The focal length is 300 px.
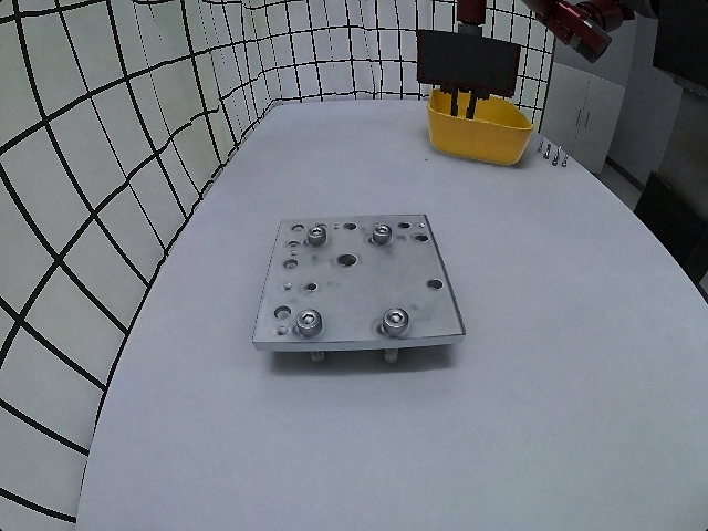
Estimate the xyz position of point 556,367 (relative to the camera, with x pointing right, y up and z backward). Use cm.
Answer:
(13.8, -7.0, -16.7)

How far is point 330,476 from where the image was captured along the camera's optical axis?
0.131 m

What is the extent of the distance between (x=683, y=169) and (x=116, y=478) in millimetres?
770

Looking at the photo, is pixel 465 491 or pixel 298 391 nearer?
pixel 465 491

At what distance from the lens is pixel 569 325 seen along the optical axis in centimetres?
19.0

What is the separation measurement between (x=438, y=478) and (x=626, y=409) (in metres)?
0.145

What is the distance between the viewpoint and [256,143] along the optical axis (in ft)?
1.567

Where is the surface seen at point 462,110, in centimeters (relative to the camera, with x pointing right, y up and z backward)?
(22.4, 31.9, -54.0)

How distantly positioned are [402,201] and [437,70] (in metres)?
0.235

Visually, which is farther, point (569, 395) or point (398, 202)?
point (398, 202)

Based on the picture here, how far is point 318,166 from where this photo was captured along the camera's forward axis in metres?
0.389

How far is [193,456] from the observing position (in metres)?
0.134

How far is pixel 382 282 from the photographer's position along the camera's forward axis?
184 mm

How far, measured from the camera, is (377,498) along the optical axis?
12.2 centimetres

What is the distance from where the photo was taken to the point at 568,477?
0.370 feet

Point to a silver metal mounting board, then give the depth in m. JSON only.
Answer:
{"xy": [340, 261], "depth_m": 0.199}

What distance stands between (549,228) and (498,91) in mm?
230
